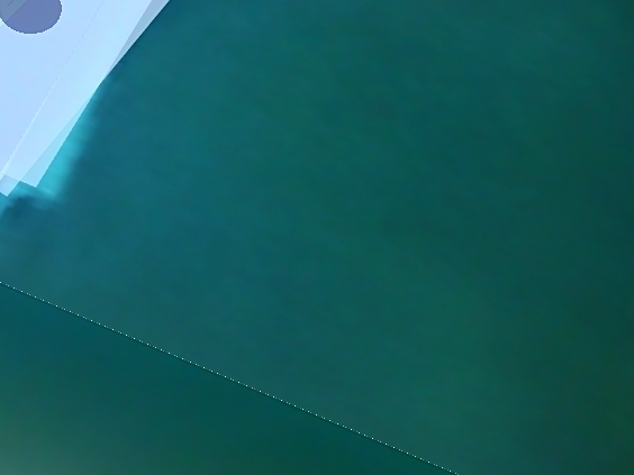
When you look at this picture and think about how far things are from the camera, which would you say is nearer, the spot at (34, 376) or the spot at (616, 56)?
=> spot at (34, 376)
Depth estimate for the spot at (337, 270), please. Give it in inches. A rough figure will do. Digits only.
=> 24
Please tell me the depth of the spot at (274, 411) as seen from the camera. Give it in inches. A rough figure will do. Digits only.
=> 23
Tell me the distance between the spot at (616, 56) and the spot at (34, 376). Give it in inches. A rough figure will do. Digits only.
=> 11
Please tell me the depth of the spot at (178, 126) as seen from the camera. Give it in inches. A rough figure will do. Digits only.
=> 25
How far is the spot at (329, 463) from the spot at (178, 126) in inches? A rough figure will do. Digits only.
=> 6
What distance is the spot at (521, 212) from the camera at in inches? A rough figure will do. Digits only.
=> 25
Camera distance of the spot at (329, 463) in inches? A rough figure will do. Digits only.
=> 22
